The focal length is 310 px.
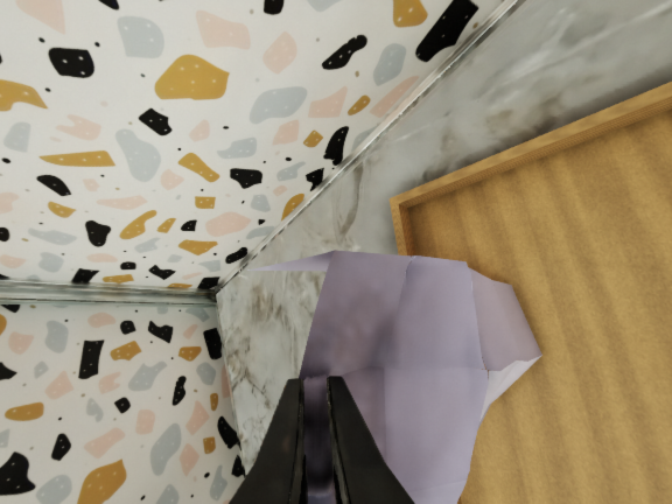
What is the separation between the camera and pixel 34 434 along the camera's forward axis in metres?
0.320

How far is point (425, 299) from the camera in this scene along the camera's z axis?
0.140 metres

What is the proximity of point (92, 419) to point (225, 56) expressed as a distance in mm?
464

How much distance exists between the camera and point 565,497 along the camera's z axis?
0.674 feet

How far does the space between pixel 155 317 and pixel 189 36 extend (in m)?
0.431

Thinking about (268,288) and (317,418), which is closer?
(317,418)

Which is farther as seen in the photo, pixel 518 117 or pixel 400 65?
pixel 400 65

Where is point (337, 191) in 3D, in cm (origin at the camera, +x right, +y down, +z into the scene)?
(-0.3, -7.2, 37.0)

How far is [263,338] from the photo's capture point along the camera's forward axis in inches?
16.59

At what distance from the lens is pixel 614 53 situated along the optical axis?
0.753ft

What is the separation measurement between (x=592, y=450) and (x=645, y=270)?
0.110 meters

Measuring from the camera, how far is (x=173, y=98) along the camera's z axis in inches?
10.15

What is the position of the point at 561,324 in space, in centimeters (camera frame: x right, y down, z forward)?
(14.2, 4.7, 21.9)

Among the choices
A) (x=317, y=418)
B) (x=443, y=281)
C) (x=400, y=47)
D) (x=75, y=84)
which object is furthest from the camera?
(x=400, y=47)

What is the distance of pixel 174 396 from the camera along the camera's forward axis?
45.1cm

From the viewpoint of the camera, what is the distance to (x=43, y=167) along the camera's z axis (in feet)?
0.845

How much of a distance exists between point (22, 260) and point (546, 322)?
54.0cm

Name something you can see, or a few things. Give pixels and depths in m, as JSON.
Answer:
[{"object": "wooden tray", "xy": [600, 125], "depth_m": 0.209}]
